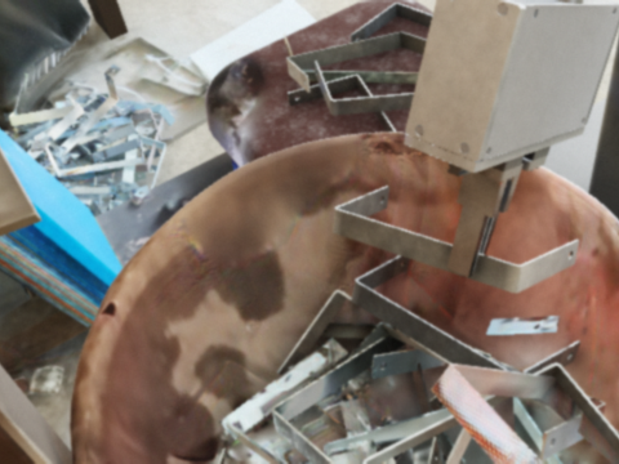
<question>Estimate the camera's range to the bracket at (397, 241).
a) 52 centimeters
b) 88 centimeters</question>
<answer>a</answer>
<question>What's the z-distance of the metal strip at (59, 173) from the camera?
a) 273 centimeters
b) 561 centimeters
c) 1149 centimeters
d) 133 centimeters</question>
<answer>d</answer>
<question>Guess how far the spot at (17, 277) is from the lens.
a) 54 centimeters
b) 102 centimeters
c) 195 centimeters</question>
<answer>b</answer>
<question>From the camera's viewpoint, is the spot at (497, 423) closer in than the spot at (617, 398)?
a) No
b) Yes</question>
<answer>b</answer>
